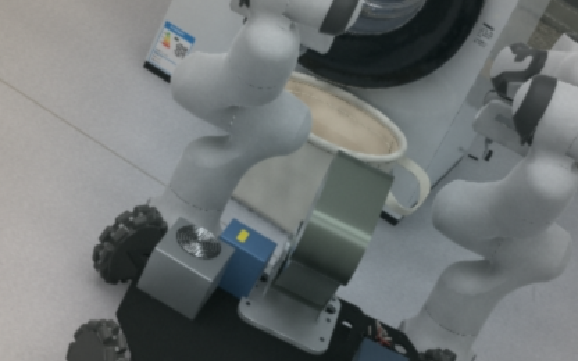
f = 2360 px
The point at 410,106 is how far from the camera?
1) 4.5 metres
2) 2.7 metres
1
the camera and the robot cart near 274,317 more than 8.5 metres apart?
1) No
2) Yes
1
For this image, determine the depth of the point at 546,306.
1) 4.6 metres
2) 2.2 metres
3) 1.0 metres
1
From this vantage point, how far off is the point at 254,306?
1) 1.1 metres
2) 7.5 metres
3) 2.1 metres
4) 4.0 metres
4
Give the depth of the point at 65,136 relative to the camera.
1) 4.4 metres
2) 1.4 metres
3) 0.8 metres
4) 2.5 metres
1
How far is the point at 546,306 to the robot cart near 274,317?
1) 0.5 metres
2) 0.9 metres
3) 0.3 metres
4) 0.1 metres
2
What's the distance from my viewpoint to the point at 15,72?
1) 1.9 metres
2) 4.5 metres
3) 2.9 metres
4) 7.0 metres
2
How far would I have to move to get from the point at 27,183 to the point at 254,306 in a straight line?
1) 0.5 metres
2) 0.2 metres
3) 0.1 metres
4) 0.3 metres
1
